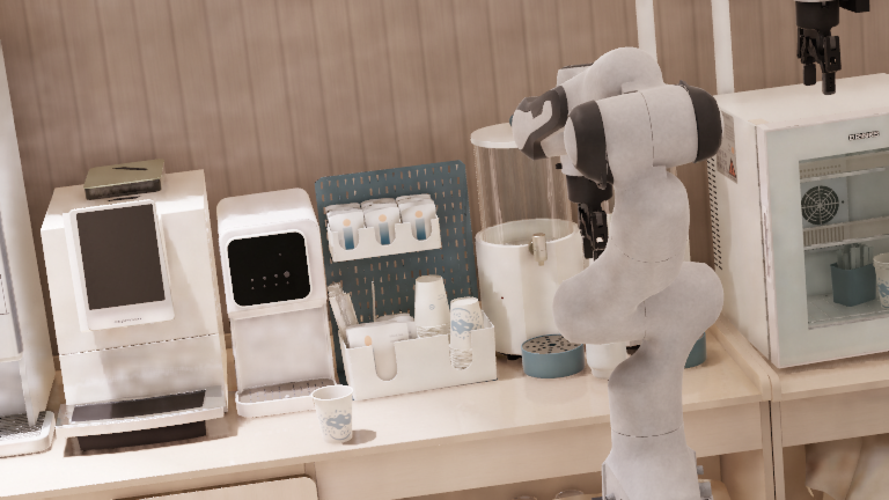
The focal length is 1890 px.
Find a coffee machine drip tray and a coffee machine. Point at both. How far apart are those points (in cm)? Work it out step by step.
Coffee machine drip tray: pixel (85, 423), depth ≈ 339.5 cm
Coffee machine: pixel (119, 300), depth ≈ 334.5 cm
Gap across the image ≈ 23.2 cm
Depth gap = 339.5 − 334.5 = 5.0 cm
Total distance = √(gap across the image² + depth gap²) = √(23.2² + 5.0²) = 23.7 cm
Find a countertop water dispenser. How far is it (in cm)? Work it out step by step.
Pixel: (295, 335)
Edges: (263, 192), (287, 381)
Size in the image = √((287 − 263)² + (381 − 192)²) = 191 px
Physical size ≈ 37.7 cm
Distance from the camera = focal length × physical size / size in the image = 1890 × 37.7 / 191 = 373.1 cm
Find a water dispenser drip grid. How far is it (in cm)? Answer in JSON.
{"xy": [288, 390], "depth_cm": 355.4}
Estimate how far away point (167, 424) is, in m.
3.397
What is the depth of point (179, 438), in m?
3.432
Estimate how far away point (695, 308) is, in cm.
278.8
